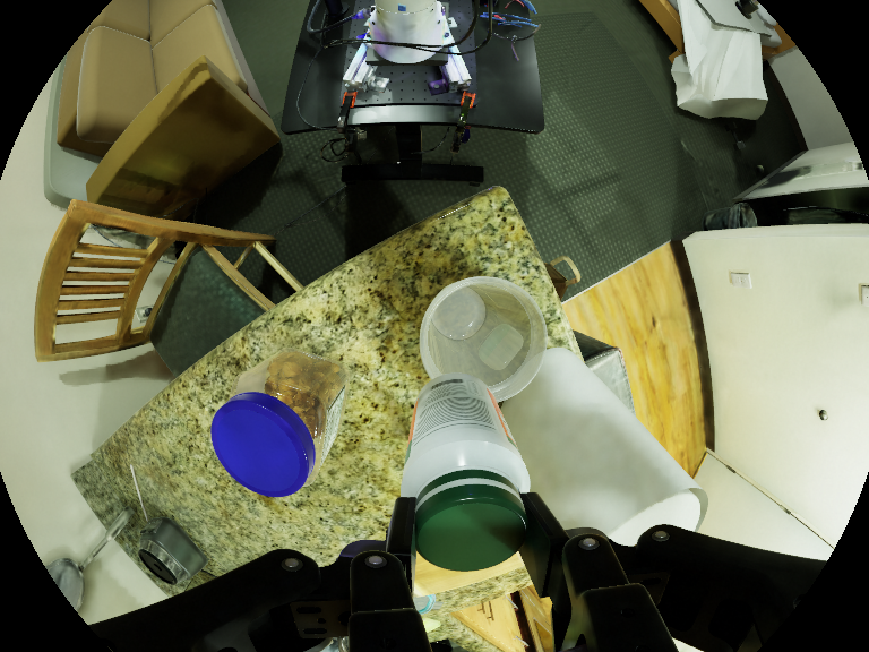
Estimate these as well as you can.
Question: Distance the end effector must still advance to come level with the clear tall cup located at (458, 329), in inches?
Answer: ~12.1 inches

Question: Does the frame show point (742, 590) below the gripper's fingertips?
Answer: yes

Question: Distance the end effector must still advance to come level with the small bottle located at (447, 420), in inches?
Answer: ~0.7 inches

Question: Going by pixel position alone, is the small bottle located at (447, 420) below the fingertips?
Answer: no

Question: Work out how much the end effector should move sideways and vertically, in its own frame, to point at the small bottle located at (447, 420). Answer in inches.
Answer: 0.3 inches left, then 1.4 inches up

